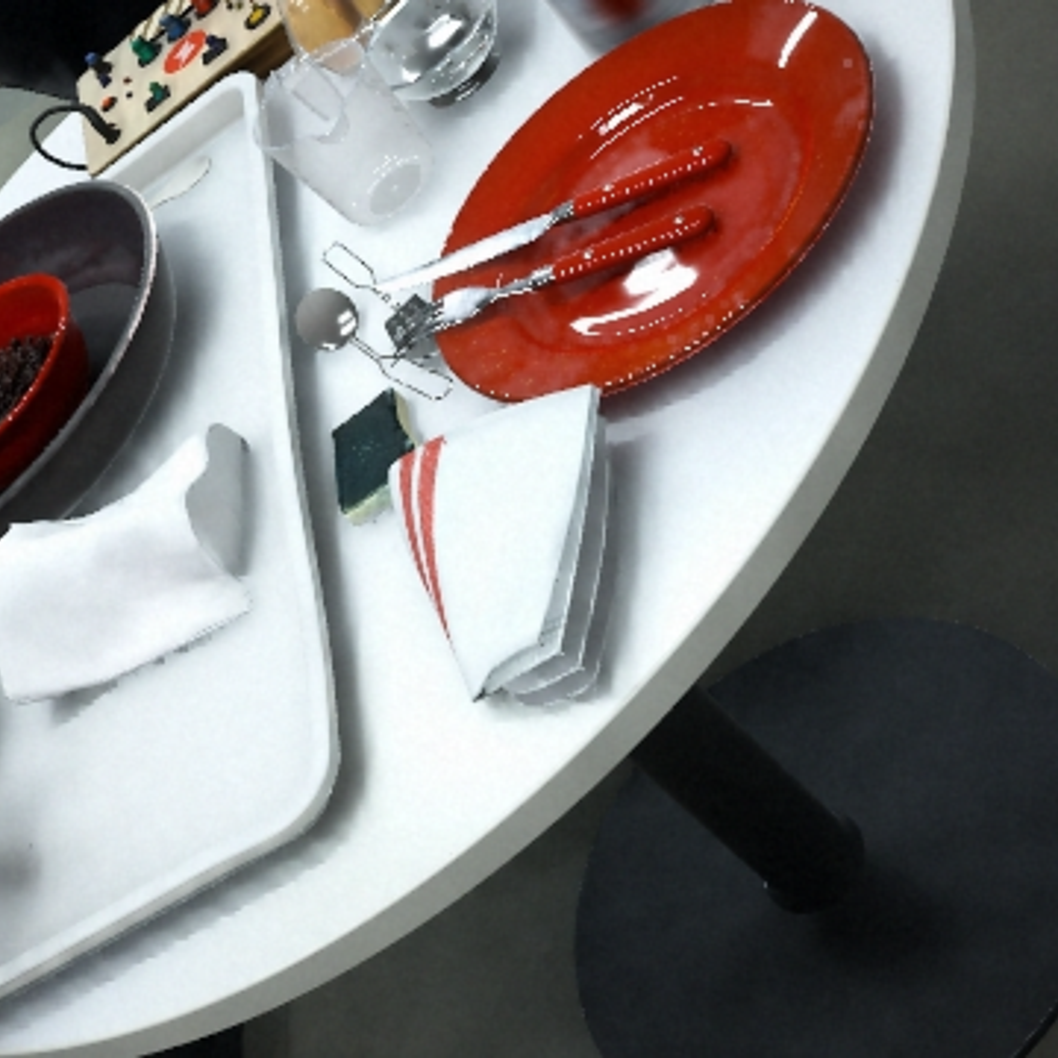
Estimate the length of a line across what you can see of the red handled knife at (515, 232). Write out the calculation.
Actual size ≈ 21.1 cm
Edges: (376, 288), (731, 147)
Size in pixels = √((731 − 376)² + (288 − 147)²) = 382 px
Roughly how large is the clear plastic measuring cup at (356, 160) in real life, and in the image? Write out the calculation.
Actual size ≈ 11.0 cm
Edges: (288, 68), (397, 214)
Size in pixels = √((397 − 288)² + (214 − 68)²) = 182 px
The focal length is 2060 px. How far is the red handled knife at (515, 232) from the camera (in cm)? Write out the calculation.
Depth = focal length × actual size / size in pixels = 2060 × 21.1 / 382 = 113.8 cm
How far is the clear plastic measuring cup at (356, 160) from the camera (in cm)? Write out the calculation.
Depth = focal length × actual size / size in pixels = 2060 × 11.0 / 182 = 124.5 cm
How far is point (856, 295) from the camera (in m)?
0.924
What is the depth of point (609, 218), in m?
1.069
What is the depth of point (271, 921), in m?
0.933
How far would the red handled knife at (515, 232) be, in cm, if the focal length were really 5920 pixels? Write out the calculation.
Depth = focal length × actual size / size in pixels = 5920 × 21.1 / 382 = 327.0 cm
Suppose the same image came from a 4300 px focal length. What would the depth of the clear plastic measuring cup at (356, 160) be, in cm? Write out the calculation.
Depth = focal length × actual size / size in pixels = 4300 × 11.0 / 182 = 259.9 cm
